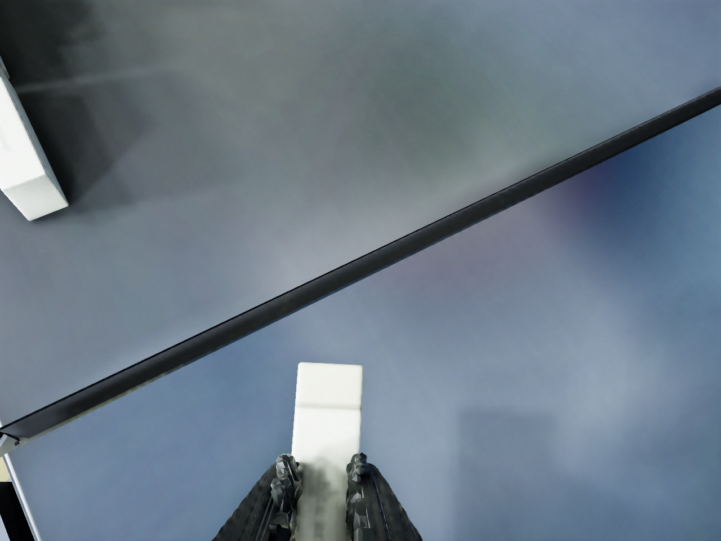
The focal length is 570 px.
From the surface at (323,98) to the surface at (573,337) it is 10.4 centimeters.
The z-distance from the camera to the surface at (396,504) is 7.5 centimeters.
The depth of the surface at (410,34) is 19.4 centimeters.
Comparing the surface at (253,273) and the surface at (413,91), the more distant object is the surface at (413,91).
In camera coordinates, the surface at (323,98) has a depth of 17.9 centimeters.
